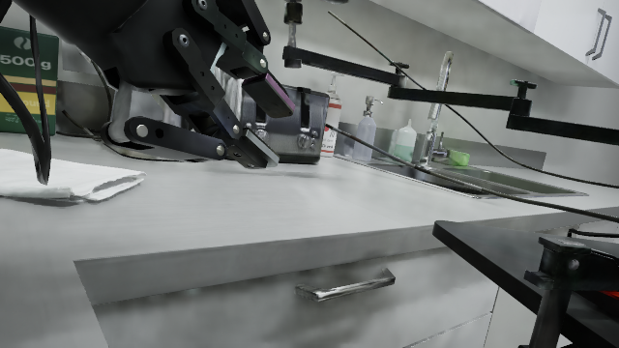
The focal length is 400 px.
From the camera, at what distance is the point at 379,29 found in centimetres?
132.0

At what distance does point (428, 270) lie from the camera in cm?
66.5

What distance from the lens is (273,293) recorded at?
1.509 feet

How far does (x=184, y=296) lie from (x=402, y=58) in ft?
4.100

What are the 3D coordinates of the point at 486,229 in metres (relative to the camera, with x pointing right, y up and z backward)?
(0.201, -0.063, -0.453)

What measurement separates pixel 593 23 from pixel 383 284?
1.669 metres

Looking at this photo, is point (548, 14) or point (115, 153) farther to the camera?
point (548, 14)

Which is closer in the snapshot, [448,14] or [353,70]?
[353,70]

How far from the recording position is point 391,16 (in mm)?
1340

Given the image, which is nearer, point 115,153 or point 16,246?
point 16,246

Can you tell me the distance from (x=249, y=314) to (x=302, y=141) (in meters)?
0.532

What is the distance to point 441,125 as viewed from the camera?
1.664 m

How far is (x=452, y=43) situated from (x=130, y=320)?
156.3 centimetres

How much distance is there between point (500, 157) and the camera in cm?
201.2

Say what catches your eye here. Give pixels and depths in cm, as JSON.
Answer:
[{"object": "soap dispenser", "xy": [368, 130], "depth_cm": 119.6}]

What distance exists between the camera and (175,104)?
0.731 ft

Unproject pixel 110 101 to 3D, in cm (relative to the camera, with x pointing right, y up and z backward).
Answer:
(-40.8, 14.8, -81.7)

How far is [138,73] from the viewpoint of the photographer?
0.181 metres
